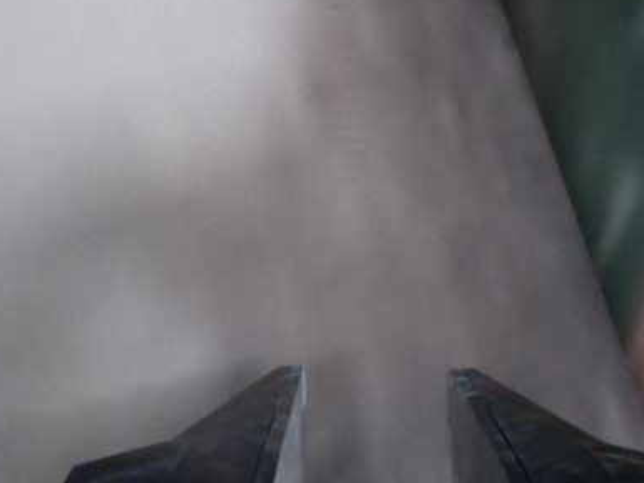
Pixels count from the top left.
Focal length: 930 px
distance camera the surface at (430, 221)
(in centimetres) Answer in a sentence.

The range from the camera to the surface at (430, 221) is 12.9cm.

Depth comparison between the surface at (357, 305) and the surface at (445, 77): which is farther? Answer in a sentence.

Looking at the surface at (357, 305) and the surface at (445, 77), the one further back is the surface at (445, 77).

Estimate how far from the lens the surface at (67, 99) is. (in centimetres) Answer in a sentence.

Seen from the camera, the surface at (67, 99) lies at a depth of 8.5cm.

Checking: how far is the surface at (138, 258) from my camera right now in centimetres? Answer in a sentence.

Measured from the camera, the surface at (138, 258) is 8.7cm away.

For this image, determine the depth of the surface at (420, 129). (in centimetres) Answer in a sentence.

The estimated depth of the surface at (420, 129) from the camera is 13.3cm.

